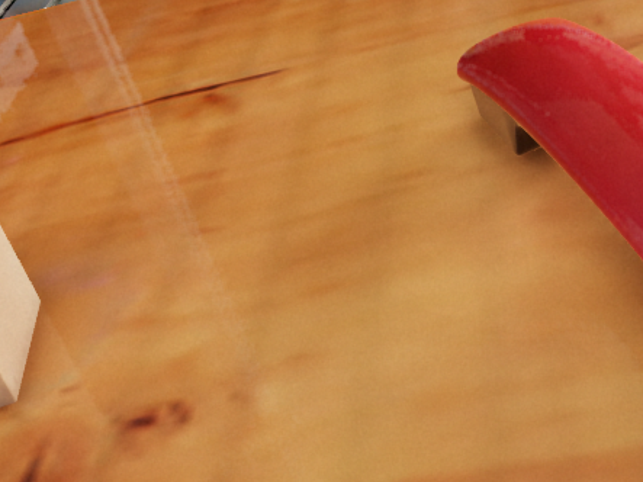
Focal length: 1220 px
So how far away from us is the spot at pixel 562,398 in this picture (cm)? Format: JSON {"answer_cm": 34.1}
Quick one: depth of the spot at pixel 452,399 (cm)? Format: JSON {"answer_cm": 35.5}
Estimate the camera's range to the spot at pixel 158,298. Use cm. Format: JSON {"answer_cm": 44.8}
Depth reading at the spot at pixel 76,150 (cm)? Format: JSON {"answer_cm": 57.4}
